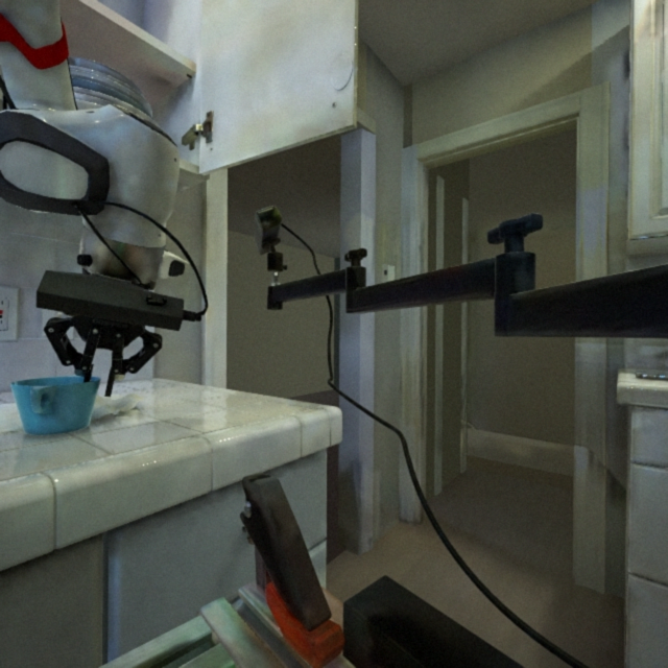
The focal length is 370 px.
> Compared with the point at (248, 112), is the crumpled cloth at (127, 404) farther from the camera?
Nope.
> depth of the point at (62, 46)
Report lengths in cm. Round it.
41 centimeters.
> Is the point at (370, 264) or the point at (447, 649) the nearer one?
The point at (447, 649).
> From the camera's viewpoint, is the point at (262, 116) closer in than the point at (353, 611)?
Nope.
